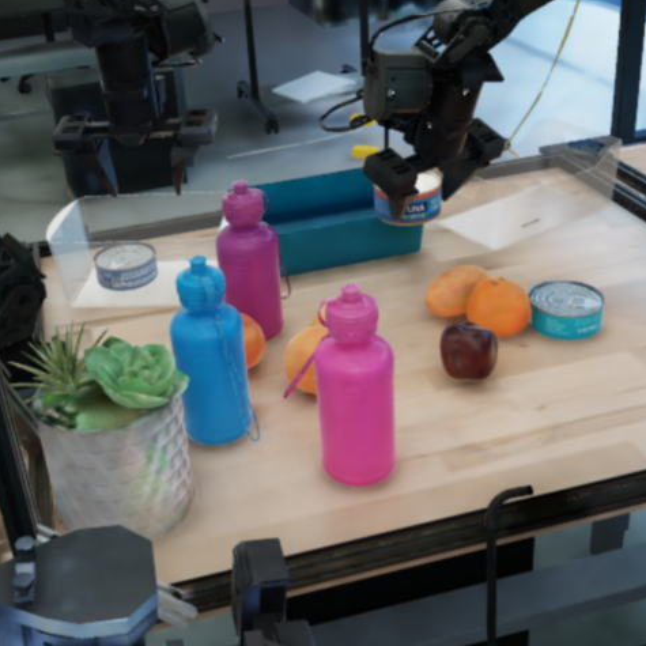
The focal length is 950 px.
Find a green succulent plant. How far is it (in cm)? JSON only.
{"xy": [117, 429], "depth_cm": 79.2}
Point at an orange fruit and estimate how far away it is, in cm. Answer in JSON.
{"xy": [498, 308], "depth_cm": 108.1}
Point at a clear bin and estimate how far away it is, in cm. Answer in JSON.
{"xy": [512, 192], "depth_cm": 126.0}
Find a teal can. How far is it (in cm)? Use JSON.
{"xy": [577, 320], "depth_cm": 107.2}
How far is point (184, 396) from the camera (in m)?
0.951
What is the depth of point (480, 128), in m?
1.176
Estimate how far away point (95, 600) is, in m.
0.412
